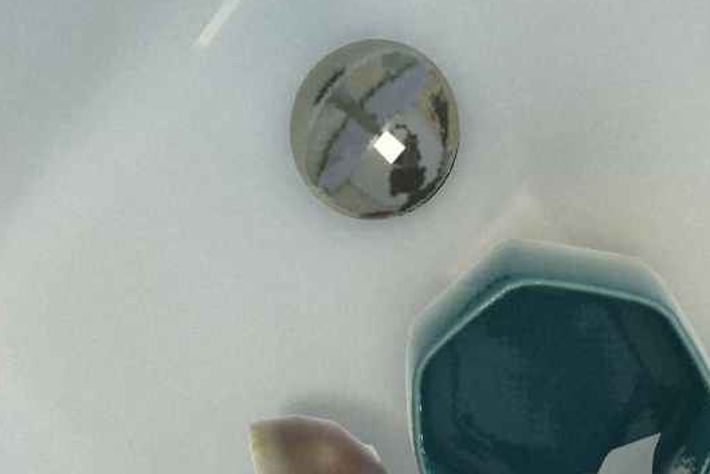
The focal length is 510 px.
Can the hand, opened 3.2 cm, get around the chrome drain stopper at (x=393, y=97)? Nope.
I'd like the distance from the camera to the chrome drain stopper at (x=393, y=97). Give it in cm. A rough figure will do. 19 cm.
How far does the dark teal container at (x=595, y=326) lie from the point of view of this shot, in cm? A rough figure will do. 19 cm.
